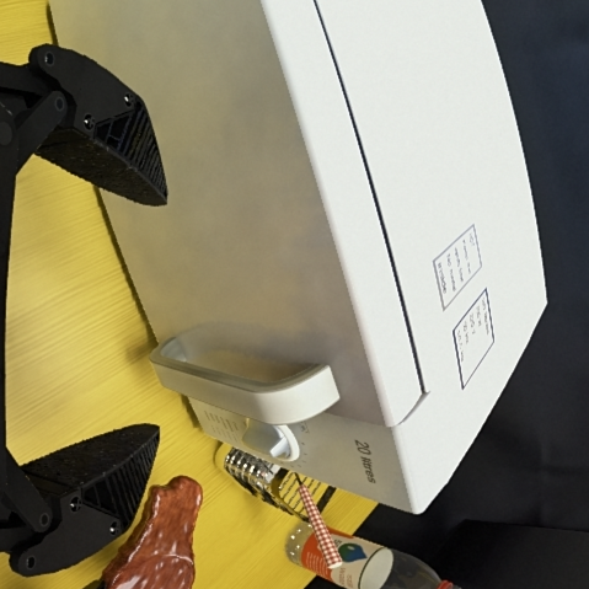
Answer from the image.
**Which one is more distant from the lens: the reddish-brown steak located at (165,583) or the clear bottle located at (371,574)? Answer in a sentence.**
The clear bottle is further away.

**Please identify which of the checkered utensil located at (320,531) and pixel (3,114) is nearest the camera. Tell me briefly.**
Pixel (3,114), by the look of it.

**Range to pixel (424,219)? No need to be exact. Tell me briefly.**
Depth: 23 cm.

